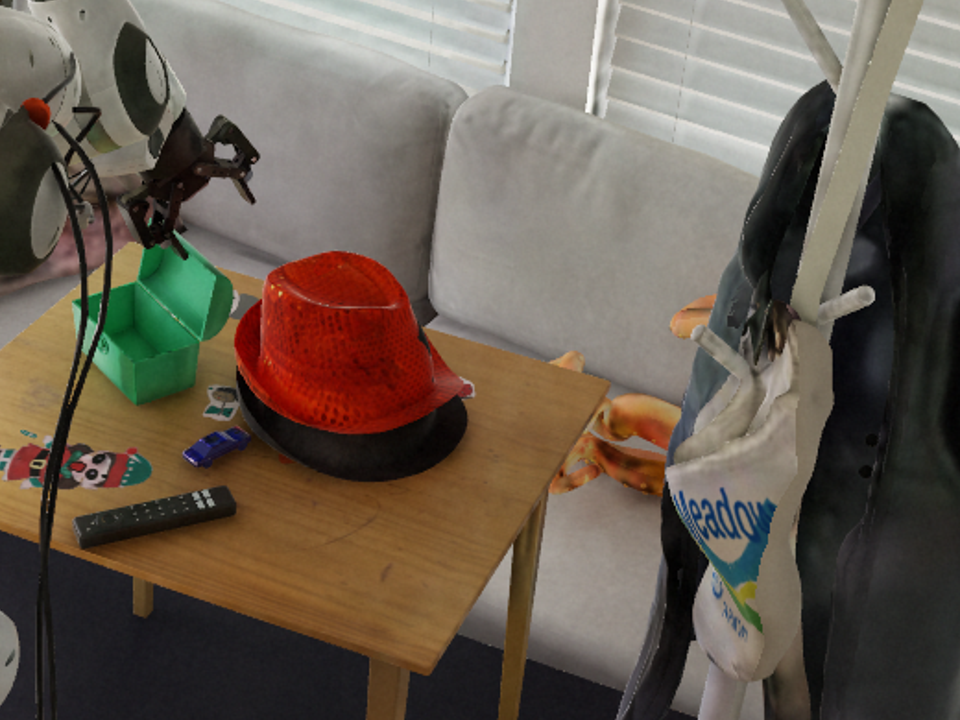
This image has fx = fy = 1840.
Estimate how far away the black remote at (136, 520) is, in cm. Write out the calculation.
True size ≈ 15.1 cm
Edges: (74, 534), (234, 499)
Apparent size = √((234 - 74)² + (534 - 499)²) = 164 px
Depth = focal length · true size / apparent size = 1840 · 15.1 / 164 = 169.4 cm
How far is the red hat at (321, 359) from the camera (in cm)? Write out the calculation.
True size ≈ 17.4 cm
Edges: (260, 399), (409, 304)
Apparent size = √((409 - 260)² + (399 - 304)²) = 177 px
Depth = focal length · true size / apparent size = 1840 · 17.4 / 177 = 180.9 cm
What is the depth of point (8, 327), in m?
2.914
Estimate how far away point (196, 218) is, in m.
3.207
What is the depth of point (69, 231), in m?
3.038
